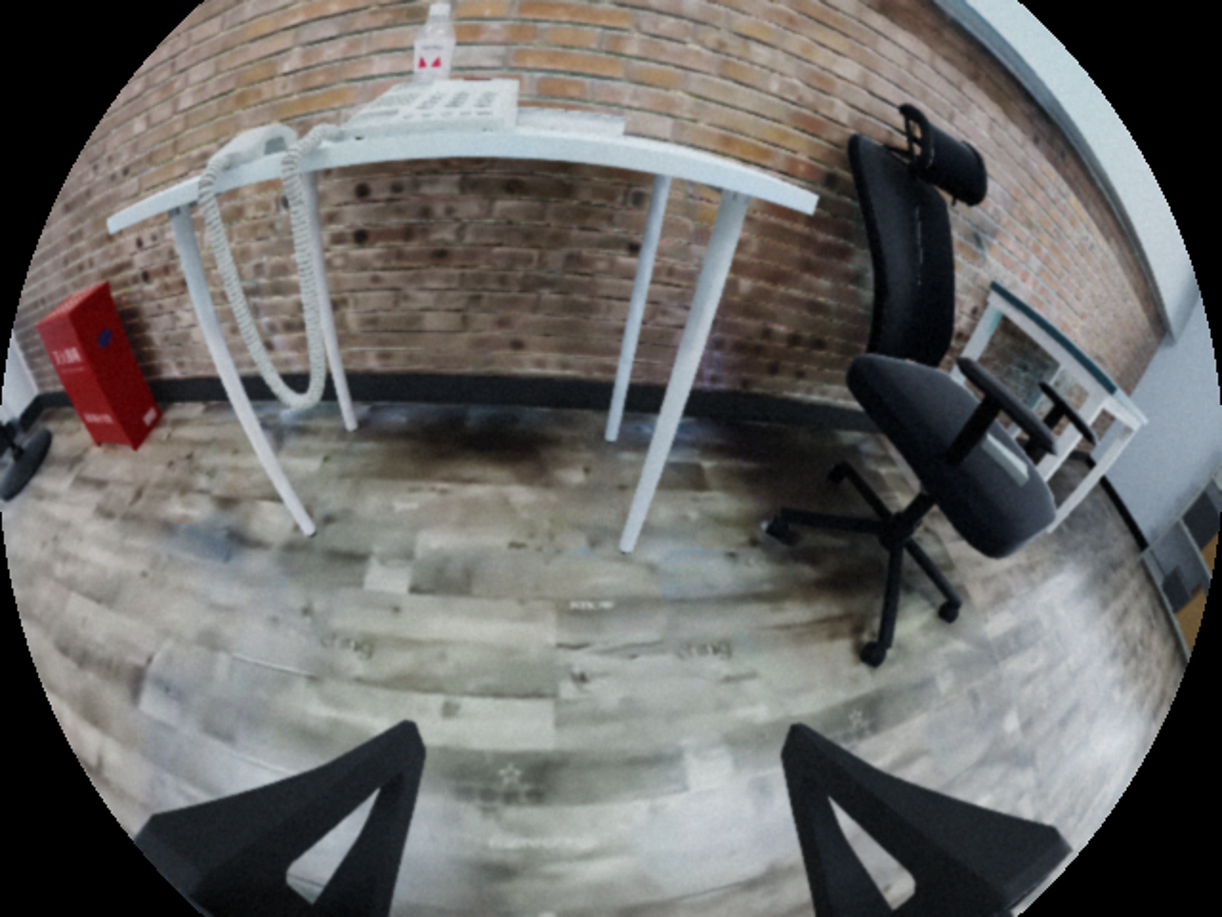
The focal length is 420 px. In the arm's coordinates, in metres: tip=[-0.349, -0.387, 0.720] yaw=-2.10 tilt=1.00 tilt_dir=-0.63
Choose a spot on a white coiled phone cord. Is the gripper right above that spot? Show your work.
White coiled phone cord: at (317, 134)
Where the gripper would land: (546, 784)
Error right in the picture ≈ -0.262 m
Error up in the picture ≈ 0.331 m
Picture right, in the arm's axes = (cos(yaw), sin(yaw)) = (cos(-2.10), sin(-2.10)) = (-0.505, -0.863)
Picture up, in the arm's axes = (-sin(yaw), cos(yaw)) = (0.863, -0.505)
Move = error right × picture right + error up × picture up = -0.262 × (-0.505, -0.863) + 0.331 × (0.863, -0.505) = (0.418, 0.059) m
New position = tip + move = (-0.349, -0.387) + (0.418, 0.059) = (0.069, -0.328) m
Distance to move = √(0.418² + 0.059²) = 0.422 m
Lined up (within 0.02 m)? 0.422 ≥ 0.02, so no
